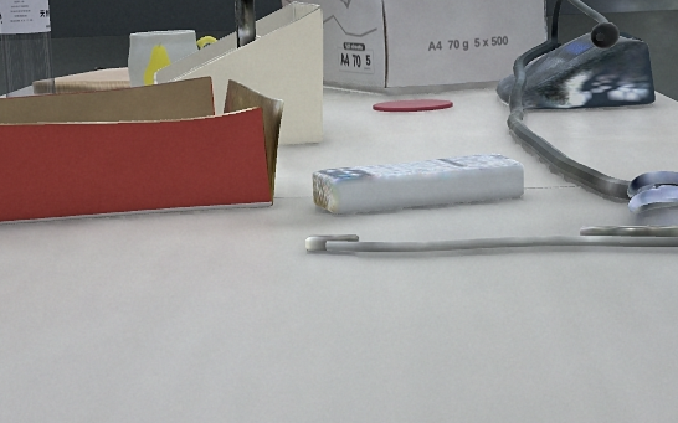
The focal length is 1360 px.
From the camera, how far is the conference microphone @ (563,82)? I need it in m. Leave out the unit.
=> 1.45
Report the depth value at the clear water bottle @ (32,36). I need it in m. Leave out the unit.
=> 1.76
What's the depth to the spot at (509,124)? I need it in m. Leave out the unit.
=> 1.28
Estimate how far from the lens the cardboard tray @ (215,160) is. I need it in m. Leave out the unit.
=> 0.94
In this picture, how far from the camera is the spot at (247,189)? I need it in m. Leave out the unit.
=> 0.94
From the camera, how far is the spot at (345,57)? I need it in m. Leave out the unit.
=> 1.78
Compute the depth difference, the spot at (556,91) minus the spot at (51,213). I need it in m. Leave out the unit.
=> 0.53
